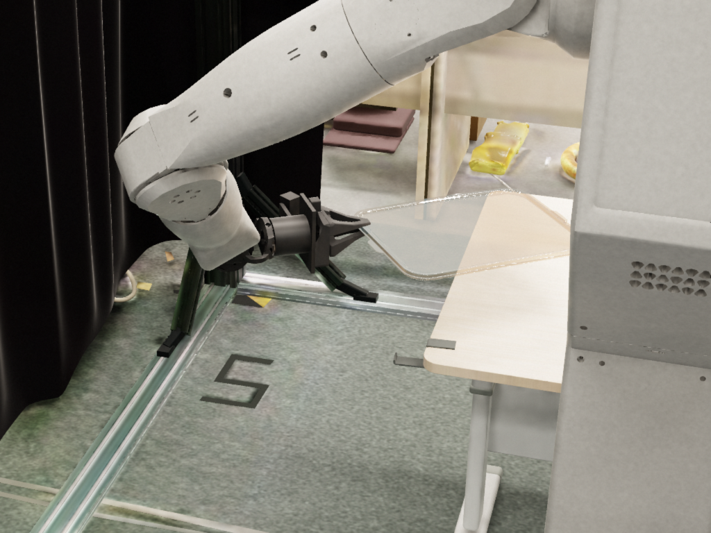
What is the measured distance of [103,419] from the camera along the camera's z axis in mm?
2733

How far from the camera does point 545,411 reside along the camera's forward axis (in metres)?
2.291

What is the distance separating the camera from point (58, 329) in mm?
2709

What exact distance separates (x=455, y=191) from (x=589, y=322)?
2450 mm

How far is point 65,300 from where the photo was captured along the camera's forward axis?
8.983ft

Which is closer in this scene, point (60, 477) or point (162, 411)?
point (60, 477)

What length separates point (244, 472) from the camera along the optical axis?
2584 millimetres

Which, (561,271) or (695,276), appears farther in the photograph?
(561,271)

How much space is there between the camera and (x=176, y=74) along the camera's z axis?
10.395ft

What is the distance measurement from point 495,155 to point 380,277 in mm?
779

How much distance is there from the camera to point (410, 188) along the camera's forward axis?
148.84 inches

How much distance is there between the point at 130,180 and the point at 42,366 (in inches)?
53.39

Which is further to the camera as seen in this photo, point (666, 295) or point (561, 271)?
point (561, 271)

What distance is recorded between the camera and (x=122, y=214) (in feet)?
10.333

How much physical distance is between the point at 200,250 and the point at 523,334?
19.12 inches

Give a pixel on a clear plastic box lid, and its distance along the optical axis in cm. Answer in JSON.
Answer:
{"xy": [533, 234], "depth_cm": 199.1}

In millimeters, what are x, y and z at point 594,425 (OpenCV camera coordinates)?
(261, 174, 1447)

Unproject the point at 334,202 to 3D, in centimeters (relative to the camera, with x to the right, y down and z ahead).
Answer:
(-5.9, -17.7, 368.3)
